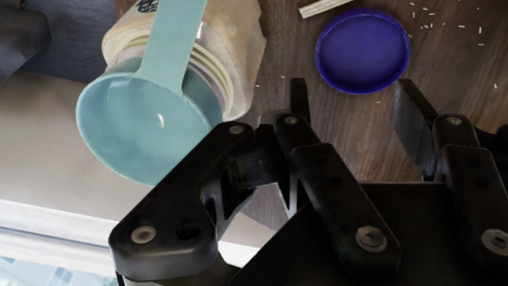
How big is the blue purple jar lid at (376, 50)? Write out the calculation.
Physical span ≈ 9.4 cm
Edges: (316, 50), (410, 50)
Apparent span = 410 − 316 = 94 px
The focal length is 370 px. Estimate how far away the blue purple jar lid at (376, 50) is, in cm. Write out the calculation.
Depth = focal length × physical span / apparent span = 370 × 9.4 / 94 = 37.0 cm
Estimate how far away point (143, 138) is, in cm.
28.0
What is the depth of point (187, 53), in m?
0.196
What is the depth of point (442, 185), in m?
0.098
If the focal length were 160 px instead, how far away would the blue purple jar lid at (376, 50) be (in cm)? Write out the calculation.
Depth = focal length × physical span / apparent span = 160 × 9.4 / 94 = 16.0 cm
